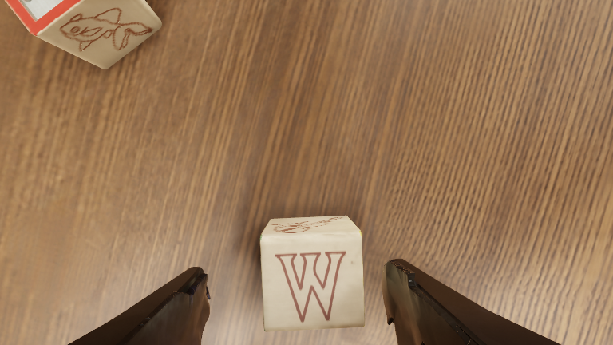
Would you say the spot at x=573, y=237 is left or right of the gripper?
Right.

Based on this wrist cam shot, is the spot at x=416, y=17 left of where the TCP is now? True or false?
False.

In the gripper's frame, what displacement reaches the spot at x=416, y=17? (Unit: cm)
Right by 4.8 cm, up by 8.0 cm, forward by 5.4 cm.

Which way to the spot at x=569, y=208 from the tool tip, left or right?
Right.

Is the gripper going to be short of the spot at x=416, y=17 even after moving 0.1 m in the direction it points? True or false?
False.

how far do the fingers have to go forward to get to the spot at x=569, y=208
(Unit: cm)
Around 2.4 cm.

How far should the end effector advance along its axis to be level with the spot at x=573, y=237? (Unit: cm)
Around 1.9 cm.

